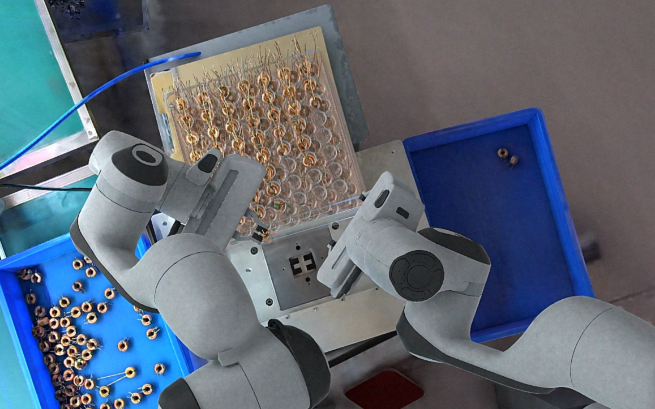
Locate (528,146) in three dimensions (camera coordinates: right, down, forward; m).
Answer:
(0.428, -0.123, 1.778)

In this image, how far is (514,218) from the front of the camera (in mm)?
1761

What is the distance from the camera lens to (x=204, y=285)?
1.00m

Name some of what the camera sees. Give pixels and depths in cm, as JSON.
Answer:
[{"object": "blue air hose", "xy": [165, 60], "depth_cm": 166.1}]

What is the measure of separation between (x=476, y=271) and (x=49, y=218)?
0.93m

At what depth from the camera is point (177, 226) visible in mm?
1343

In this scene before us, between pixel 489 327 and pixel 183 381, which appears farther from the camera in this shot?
pixel 489 327

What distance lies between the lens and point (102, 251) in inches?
47.85

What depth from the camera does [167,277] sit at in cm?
102.9

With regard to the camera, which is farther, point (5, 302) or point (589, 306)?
point (5, 302)

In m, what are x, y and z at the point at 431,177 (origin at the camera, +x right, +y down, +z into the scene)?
(0.220, -0.058, 1.776)

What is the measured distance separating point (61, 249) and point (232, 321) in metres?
0.75

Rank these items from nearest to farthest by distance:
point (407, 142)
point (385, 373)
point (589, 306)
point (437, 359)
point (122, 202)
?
point (589, 306)
point (437, 359)
point (122, 202)
point (407, 142)
point (385, 373)

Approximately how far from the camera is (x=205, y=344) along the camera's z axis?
98.7 cm

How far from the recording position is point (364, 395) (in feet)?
7.40

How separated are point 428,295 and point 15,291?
35.63 inches

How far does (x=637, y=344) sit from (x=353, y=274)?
0.44 metres

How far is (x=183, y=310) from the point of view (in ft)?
3.27
